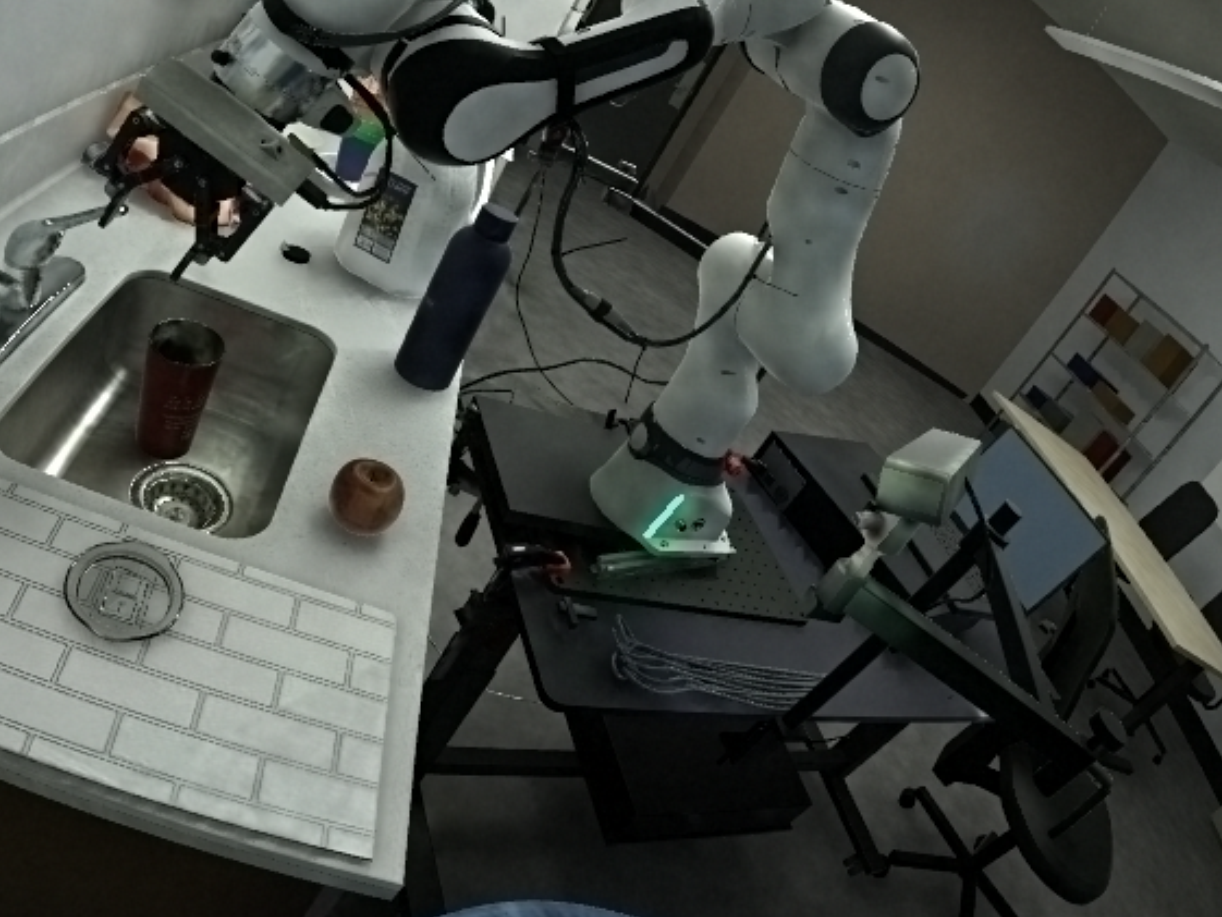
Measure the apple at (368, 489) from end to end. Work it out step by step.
Real size ≈ 6.5 cm
Edges: (354, 533), (378, 462)
Size in pixels = √((378 - 354)² + (533 - 462)²) = 75 px
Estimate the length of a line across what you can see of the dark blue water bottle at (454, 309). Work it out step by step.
Real size ≈ 6.9 cm
Edges: (425, 295), (481, 323)
Size in pixels = √((481 - 425)² + (323 - 295)²) = 63 px
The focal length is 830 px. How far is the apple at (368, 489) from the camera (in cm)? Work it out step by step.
Distance = focal length × real size / size in pixels = 830 × 6.5 / 75 = 71.9 cm
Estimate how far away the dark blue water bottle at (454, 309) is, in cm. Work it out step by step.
Distance = focal length × real size / size in pixels = 830 × 6.9 / 63 = 90.9 cm
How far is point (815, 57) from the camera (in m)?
0.634
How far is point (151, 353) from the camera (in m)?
0.778
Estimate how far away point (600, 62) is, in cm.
51.5
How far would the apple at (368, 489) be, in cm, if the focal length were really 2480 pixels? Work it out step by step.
Distance = focal length × real size / size in pixels = 2480 × 6.5 / 75 = 214.9 cm
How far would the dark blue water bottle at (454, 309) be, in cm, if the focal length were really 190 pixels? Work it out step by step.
Distance = focal length × real size / size in pixels = 190 × 6.9 / 63 = 20.8 cm
